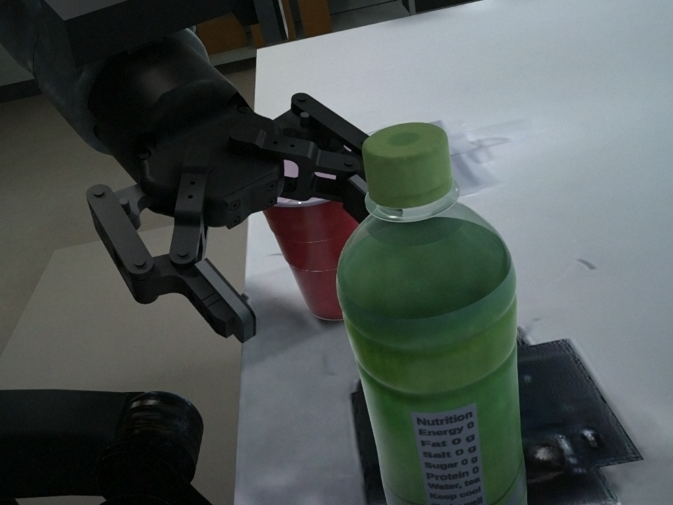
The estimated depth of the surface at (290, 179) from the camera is 0.368 m.
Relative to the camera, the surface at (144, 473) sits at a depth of 0.735 m.
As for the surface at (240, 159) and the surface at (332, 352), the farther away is the surface at (332, 352).
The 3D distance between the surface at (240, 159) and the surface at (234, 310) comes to 0.092 m.
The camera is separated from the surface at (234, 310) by 0.286 m.
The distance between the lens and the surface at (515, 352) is 0.253 m.
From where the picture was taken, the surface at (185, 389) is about 1.607 m away.
